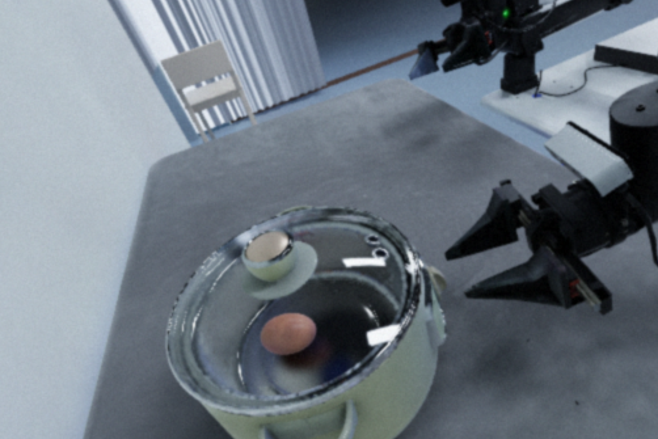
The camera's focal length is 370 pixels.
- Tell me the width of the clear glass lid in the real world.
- about 228 millimetres
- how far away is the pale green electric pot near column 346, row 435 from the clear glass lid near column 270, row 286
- about 130 millimetres
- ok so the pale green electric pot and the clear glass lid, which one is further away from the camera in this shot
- the clear glass lid
